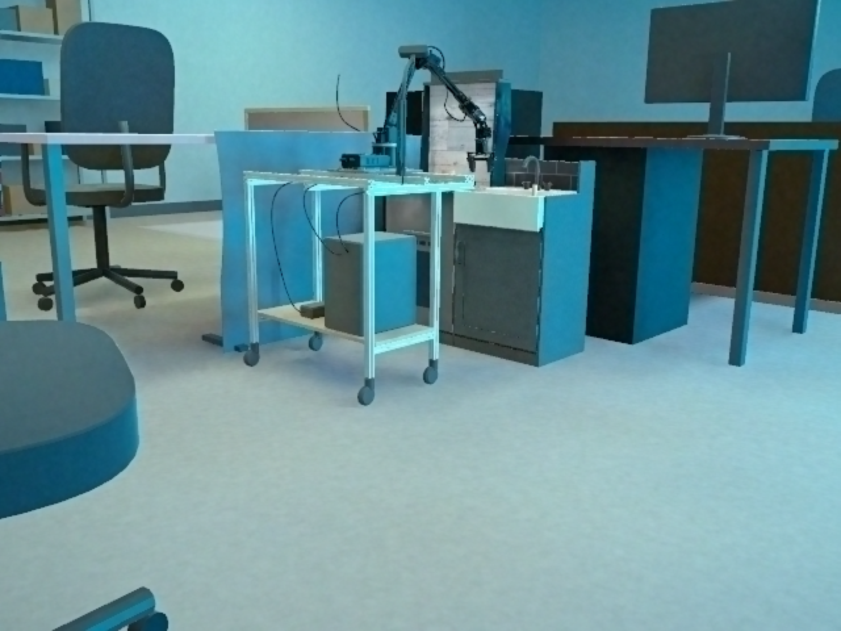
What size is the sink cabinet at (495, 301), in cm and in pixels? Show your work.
Physical span ≈ 37.7 cm
Edges: (494, 341), (499, 227)
Span in pixels = √((499 − 494)² + (341 − 227)²) = 114 px
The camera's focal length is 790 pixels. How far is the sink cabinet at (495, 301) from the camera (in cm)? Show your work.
Distance = focal length × physical span ÷ span in pixels = 790 × 37.7 ÷ 114 = 261.3 cm
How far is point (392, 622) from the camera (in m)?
1.19
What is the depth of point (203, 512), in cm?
152.8
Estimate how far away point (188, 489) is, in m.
1.62
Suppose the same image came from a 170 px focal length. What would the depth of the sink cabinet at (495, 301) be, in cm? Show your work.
Distance = focal length × physical span ÷ span in pixels = 170 × 37.7 ÷ 114 = 56.2 cm
